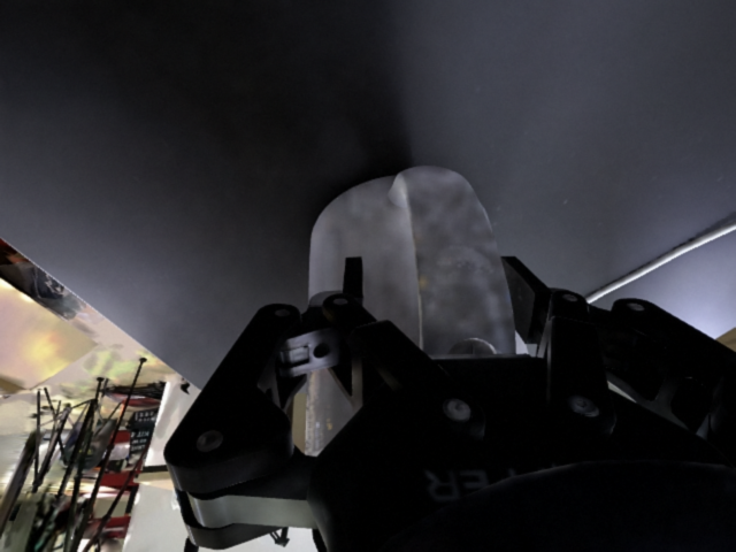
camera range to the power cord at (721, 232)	11.3 in
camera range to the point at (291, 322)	4.4 in
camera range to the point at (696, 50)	7.1 in
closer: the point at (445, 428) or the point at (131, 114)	the point at (445, 428)
